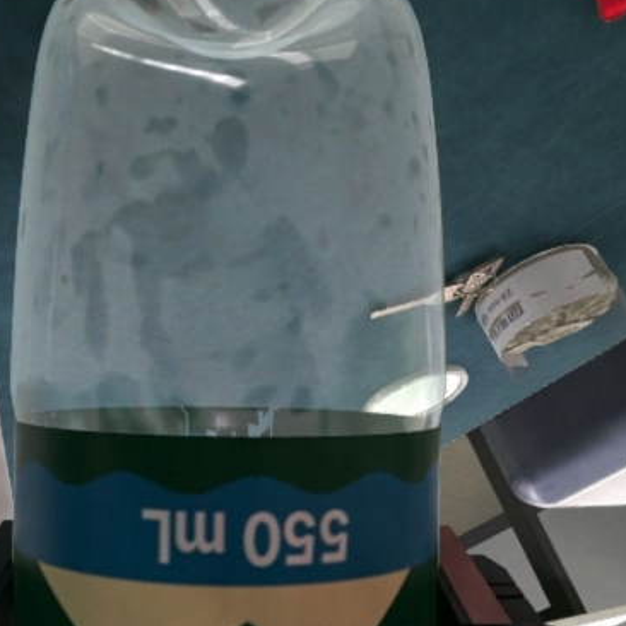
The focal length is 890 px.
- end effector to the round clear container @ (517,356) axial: 9.1 inches
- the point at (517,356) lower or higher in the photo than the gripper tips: Higher
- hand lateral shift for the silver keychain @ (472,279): 3.9 inches right
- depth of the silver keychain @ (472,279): 14.3 inches
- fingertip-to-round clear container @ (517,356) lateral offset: 4.7 inches right
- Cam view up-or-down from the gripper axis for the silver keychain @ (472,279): Up
